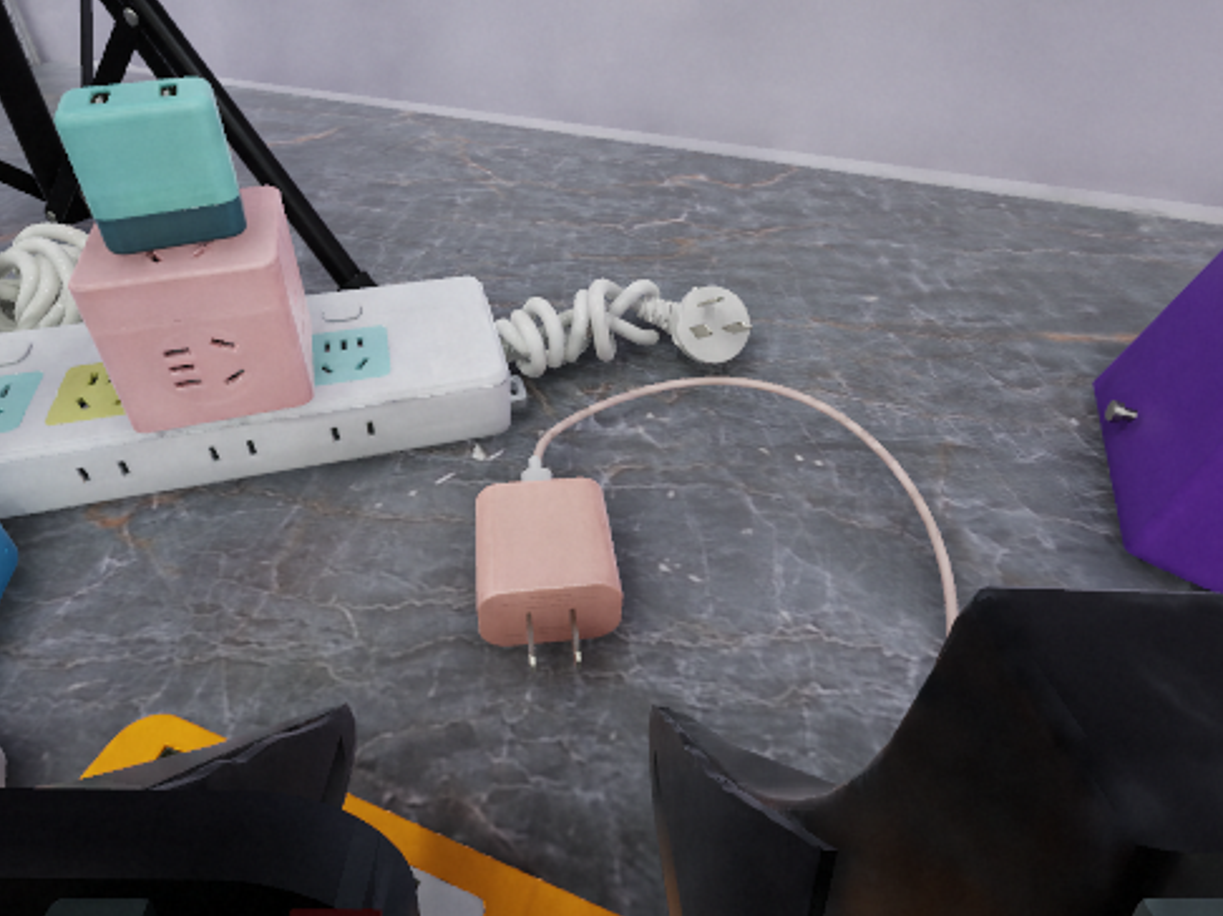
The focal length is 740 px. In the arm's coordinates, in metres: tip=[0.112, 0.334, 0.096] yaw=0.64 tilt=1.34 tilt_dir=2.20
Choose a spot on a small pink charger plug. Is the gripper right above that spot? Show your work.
Small pink charger plug: pixel (557, 554)
Where the gripper would land: (511, 860)
Gap right in the picture ~ 0.011 m
Gap up in the picture ~ 0.069 m
Picture right, in the arm's axes = (cos(yaw), sin(yaw)) = (cos(0.64), sin(0.64)) = (0.802, 0.597)
Picture up, in the arm's axes = (-sin(yaw), cos(yaw)) = (-0.597, 0.802)
Move = gap right * picture right + gap up * picture up = 0.011 * (0.802, 0.597) + 0.069 * (-0.597, 0.802) = (-0.032, 0.062) m
Target = tip + move = (0.112, 0.334) + (-0.032, 0.062) = (0.080, 0.396) m
Distance to move = sqrt((-0.032)**2 + 0.062**2) = 0.070 m
Lined up (within 0.02 m)? 0.070 >= 0.02, so no
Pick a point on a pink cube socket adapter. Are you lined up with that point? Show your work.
Pink cube socket adapter: pixel (189, 335)
Where the gripper would land: (511, 860)
Gap right in the picture ~ -0.106 m
Gap up in the picture ~ 0.122 m
Picture right, in the arm's axes = (cos(yaw), sin(yaw)) = (cos(0.64), sin(0.64)) = (0.802, 0.597)
Picture up, in the arm's axes = (-sin(yaw), cos(yaw)) = (-0.597, 0.802)
Move = gap right * picture right + gap up * picture up = -0.106 * (0.802, 0.597) + 0.122 * (-0.597, 0.802) = (-0.158, 0.035) m
Target = tip + move = (0.112, 0.334) + (-0.158, 0.035) = (-0.046, 0.369) m
Distance to move = sqrt((-0.158)**2 + 0.035**2) = 0.162 m
Lined up (within 0.02 m)? 0.162 >= 0.02, so no
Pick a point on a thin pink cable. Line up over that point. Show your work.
Thin pink cable: pixel (690, 381)
Where the gripper would land: (511, 860)
Gap right in the picture ~ 0.061 m
Gap up in the picture ~ 0.156 m
Picture right, in the arm's axes = (cos(yaw), sin(yaw)) = (cos(0.64), sin(0.64)) = (0.802, 0.597)
Picture up, in the arm's axes = (-sin(yaw), cos(yaw)) = (-0.597, 0.802)
Move = gap right * picture right + gap up * picture up = 0.061 * (0.802, 0.597) + 0.156 * (-0.597, 0.802) = (-0.044, 0.162) m
Target = tip + move = (0.112, 0.334) + (-0.044, 0.162) = (0.068, 0.496) m
Distance to move = sqrt((-0.044)**2 + 0.162**2) = 0.168 m
Lined up before the move (within 0.02 m)? 0.168 >= 0.02, so no
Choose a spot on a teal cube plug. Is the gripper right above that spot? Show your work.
Teal cube plug: pixel (134, 182)
Where the gripper would land: (511, 860)
Gap right in the picture ~ -0.115 m
Gap up in the picture ~ 0.134 m
Picture right, in the arm's axes = (cos(yaw), sin(yaw)) = (cos(0.64), sin(0.64)) = (0.802, 0.597)
Picture up, in the arm's axes = (-sin(yaw), cos(yaw)) = (-0.597, 0.802)
Move = gap right * picture right + gap up * picture up = -0.115 * (0.802, 0.597) + 0.134 * (-0.597, 0.802) = (-0.172, 0.039) m
Target = tip + move = (0.112, 0.334) + (-0.172, 0.039) = (-0.060, 0.373) m
Distance to move = sqrt((-0.172)**2 + 0.039**2) = 0.176 m
Lined up (within 0.02 m)? 0.176 >= 0.02, so no
